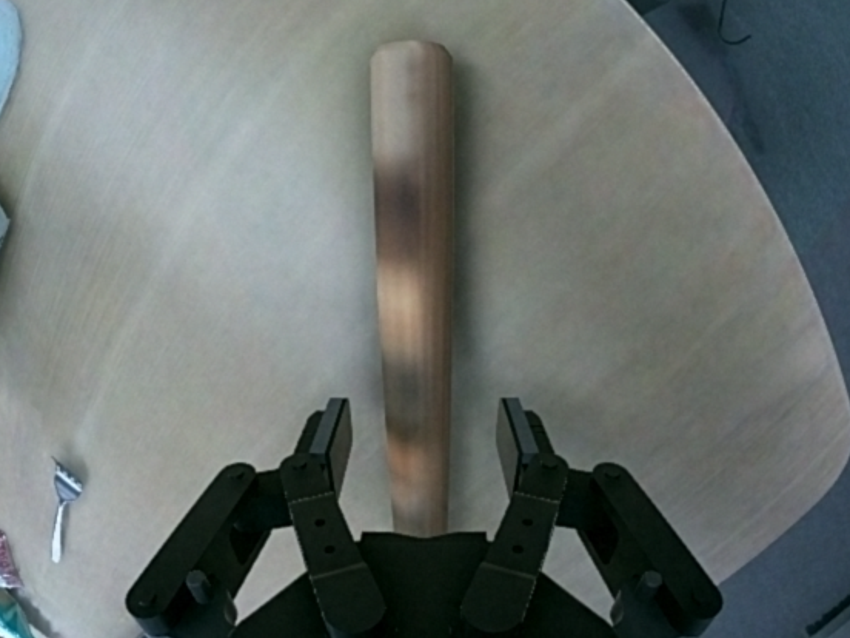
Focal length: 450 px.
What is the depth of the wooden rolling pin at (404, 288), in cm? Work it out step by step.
Physical size ≈ 2.6 cm
Edges: (377, 288), (452, 288)
Size in pixels = 452 − 377 = 75 px
Distance from the camera = focal length × physical size ÷ size in pixels = 450 × 2.6 ÷ 75 = 15.6 cm
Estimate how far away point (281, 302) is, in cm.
17.6
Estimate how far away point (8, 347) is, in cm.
18.4
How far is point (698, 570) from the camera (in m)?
0.084
